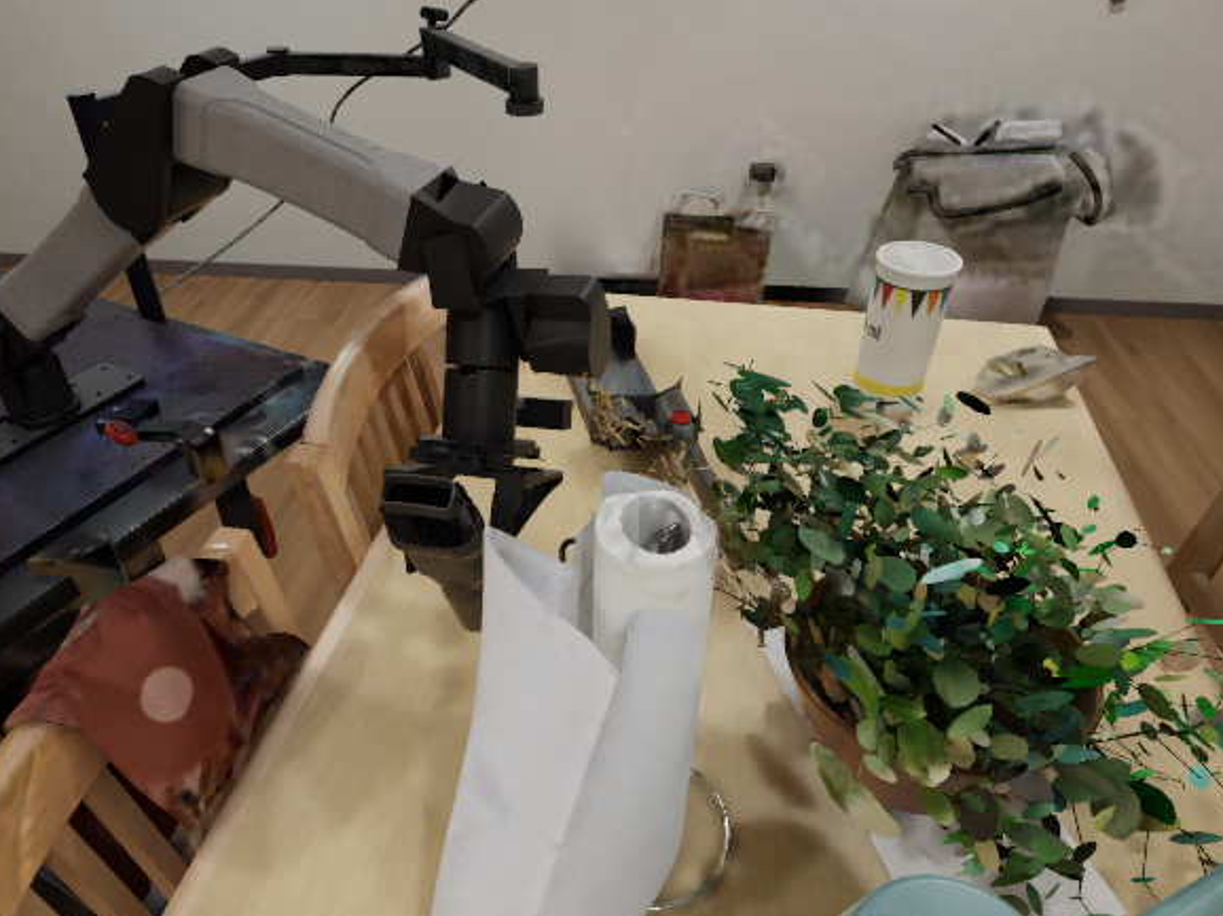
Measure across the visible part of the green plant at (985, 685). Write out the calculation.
Actual size: about 36.7 cm
Opposite edges: (728, 402), (1125, 840)
Apparent size = sqrt((1125 - 728)^2 + (840 - 402)^2) = 591 px
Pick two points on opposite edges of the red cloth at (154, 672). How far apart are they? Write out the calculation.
Actual size: about 16.3 cm
Opposite edges: (76, 620), (258, 742)
Apparent size = sqrt((258 - 76)^2 + (742 - 620)^2) = 219 px
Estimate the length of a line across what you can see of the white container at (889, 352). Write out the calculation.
Actual size: about 8.1 cm
Opposite edges: (865, 314), (936, 337)
Apparent size = sqrt((936 - 865)^2 + (337 - 314)^2) = 75 px
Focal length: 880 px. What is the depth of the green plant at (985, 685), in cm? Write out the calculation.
Depth = focal length * actual size / apparent size = 880 * 36.7 / 591 = 54.6 cm
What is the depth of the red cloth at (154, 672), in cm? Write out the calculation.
Depth = focal length * actual size / apparent size = 880 * 16.3 / 219 = 65.5 cm
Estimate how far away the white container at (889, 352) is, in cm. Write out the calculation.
Depth = focal length * actual size / apparent size = 880 * 8.1 / 75 = 95.0 cm
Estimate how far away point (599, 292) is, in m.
0.626
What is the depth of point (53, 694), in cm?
57.6
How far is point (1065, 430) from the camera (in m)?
1.005
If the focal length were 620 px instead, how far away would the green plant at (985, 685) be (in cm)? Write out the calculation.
Depth = focal length * actual size / apparent size = 620 * 36.7 / 591 = 38.5 cm
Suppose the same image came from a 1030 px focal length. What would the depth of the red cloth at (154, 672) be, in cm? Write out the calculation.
Depth = focal length * actual size / apparent size = 1030 * 16.3 / 219 = 76.7 cm
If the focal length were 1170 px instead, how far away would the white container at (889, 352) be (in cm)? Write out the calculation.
Depth = focal length * actual size / apparent size = 1170 * 8.1 / 75 = 126.4 cm
